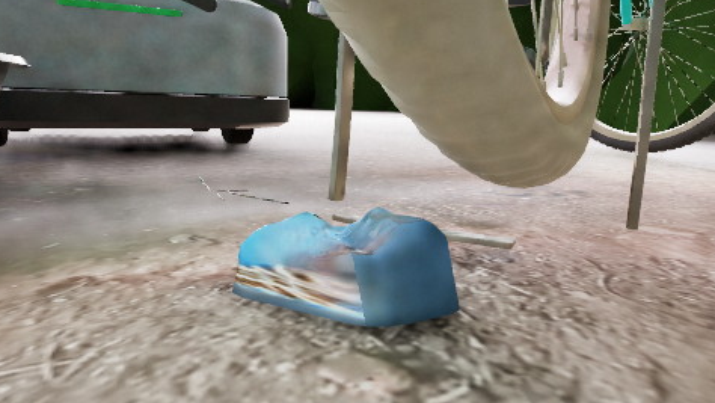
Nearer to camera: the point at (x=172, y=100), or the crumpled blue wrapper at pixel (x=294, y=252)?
The crumpled blue wrapper at pixel (x=294, y=252).
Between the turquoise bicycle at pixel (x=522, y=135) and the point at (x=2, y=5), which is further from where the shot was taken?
The point at (x=2, y=5).
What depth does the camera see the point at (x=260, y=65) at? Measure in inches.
32in.
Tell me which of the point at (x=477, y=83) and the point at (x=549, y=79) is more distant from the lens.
The point at (x=549, y=79).
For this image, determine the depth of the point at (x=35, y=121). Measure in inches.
26in.
